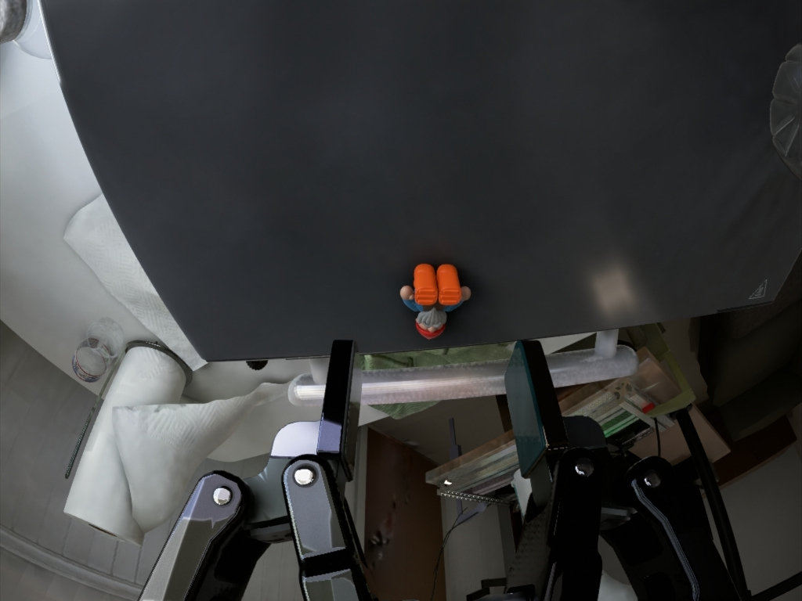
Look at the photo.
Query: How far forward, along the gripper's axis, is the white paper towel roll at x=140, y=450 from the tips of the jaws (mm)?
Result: 63
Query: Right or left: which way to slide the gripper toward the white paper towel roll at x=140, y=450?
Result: left
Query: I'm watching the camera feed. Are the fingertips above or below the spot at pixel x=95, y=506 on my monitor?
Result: above
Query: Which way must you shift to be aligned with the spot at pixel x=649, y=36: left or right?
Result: right
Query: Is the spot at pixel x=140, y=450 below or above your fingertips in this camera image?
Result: below
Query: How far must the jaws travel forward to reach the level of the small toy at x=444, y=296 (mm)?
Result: 18
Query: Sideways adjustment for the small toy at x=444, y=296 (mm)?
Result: right 4
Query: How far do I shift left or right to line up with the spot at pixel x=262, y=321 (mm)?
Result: left 71
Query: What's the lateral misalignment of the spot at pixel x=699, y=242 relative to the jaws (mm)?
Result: right 120
